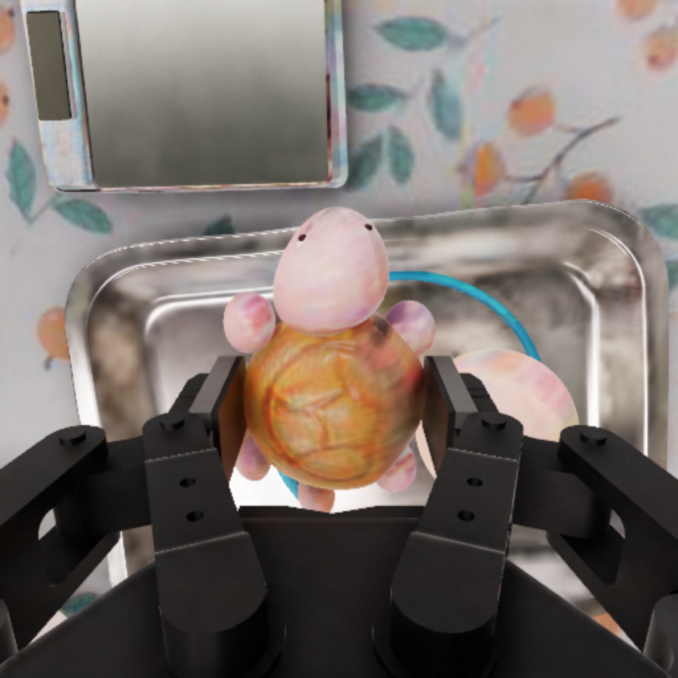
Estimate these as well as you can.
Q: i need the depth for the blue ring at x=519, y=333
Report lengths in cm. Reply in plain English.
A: Maybe 25.5 cm.
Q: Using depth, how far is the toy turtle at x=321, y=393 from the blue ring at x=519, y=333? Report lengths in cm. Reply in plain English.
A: I'd say 14.1 cm.
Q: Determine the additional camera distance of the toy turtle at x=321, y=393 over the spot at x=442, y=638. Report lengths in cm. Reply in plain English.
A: It's 8.1 cm farther away.
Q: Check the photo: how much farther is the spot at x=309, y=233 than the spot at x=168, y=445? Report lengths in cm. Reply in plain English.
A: Close to 2.7 cm.
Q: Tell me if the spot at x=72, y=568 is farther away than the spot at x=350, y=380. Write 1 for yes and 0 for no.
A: 0
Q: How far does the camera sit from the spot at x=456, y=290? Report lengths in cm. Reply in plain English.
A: Roughly 25.5 cm.
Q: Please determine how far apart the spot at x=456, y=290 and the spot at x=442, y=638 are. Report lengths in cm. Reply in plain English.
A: Just about 20.5 cm.
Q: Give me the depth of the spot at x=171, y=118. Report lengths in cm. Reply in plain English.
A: About 23.0 cm from the camera.
